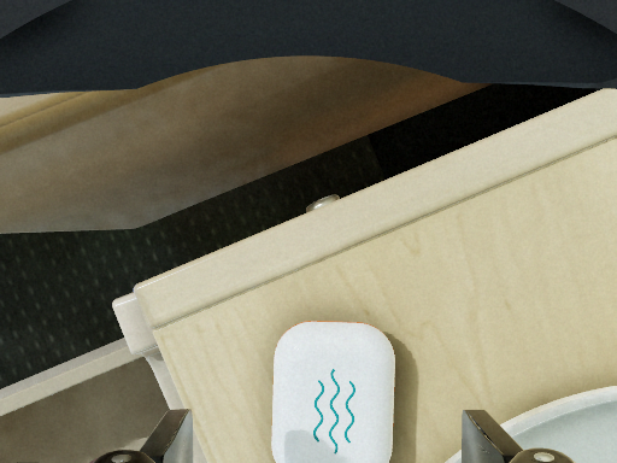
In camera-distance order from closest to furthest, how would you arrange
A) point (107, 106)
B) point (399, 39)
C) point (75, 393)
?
point (399, 39), point (107, 106), point (75, 393)

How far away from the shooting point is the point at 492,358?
9.32 inches

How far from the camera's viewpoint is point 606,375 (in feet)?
0.777

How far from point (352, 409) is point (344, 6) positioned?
0.209m

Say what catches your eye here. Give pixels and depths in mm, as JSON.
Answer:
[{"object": "white case", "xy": [341, 365], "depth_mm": 214}]

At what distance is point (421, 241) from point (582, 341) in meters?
0.074

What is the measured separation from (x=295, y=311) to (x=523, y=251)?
0.300ft

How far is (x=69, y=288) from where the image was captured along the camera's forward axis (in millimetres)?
963

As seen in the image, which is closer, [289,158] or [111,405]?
[111,405]

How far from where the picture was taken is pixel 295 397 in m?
0.215

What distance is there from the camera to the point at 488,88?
0.980 metres

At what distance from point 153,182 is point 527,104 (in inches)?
26.82

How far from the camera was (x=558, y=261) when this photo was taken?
0.774 feet

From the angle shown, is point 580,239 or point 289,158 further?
point 289,158

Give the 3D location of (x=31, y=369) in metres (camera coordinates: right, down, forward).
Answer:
(-0.440, 0.219, 0.965)

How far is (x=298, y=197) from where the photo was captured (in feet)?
3.161

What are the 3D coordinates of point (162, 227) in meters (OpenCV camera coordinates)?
(-0.232, -0.007, 0.963)

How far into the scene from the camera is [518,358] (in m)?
0.237
